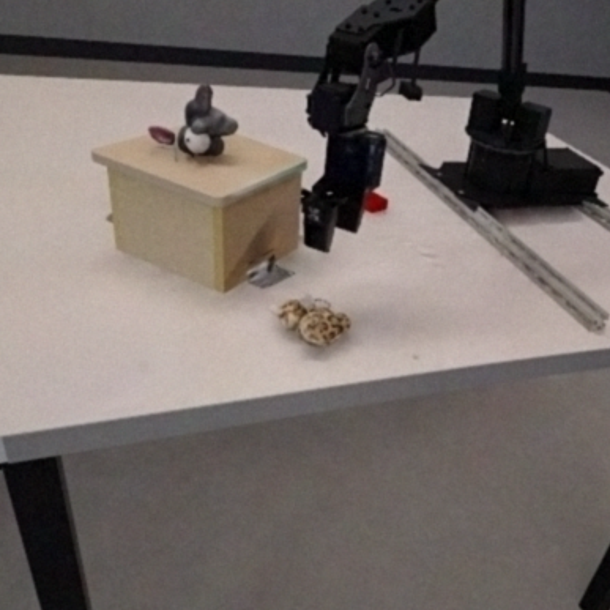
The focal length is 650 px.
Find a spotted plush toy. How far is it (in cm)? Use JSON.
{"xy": [312, 333], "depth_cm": 56.7}
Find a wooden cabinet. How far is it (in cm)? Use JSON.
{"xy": [226, 200], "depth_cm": 58.4}
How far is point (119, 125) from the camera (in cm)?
97.3
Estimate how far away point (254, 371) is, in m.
0.55
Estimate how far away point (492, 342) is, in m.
0.65
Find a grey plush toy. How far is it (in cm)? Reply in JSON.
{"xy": [205, 128], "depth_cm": 61.4}
